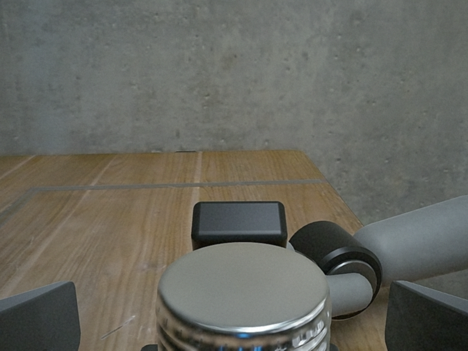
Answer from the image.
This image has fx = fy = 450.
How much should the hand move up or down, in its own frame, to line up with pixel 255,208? down: 20 mm
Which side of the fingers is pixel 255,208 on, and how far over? right: 10 mm
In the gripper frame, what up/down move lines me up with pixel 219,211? down: 21 mm
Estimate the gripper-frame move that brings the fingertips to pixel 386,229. right: 123 mm; down: 96 mm; forward: 252 mm
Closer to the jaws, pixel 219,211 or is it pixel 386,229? pixel 219,211
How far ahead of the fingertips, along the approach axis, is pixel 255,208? about 107 mm
